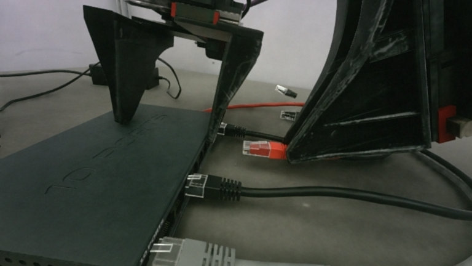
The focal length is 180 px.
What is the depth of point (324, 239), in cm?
10.5
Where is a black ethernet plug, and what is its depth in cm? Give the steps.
Position in the image: (286, 93)
Edge pixels: (276, 87), (296, 96)
Span in the image = √((296 − 276)² + (96 − 87)²) = 22 px
Real span ≈ 4.4 cm
Depth = focal length × real span ÷ span in the image = 180 × 4.4 ÷ 22 = 36.0 cm
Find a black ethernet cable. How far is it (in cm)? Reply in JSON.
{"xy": [349, 194], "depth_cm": 9.8}
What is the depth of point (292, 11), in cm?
51.2
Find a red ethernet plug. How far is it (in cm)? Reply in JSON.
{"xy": [279, 149], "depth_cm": 14.4}
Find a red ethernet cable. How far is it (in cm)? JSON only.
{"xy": [255, 104], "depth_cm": 31.5}
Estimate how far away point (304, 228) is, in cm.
11.0
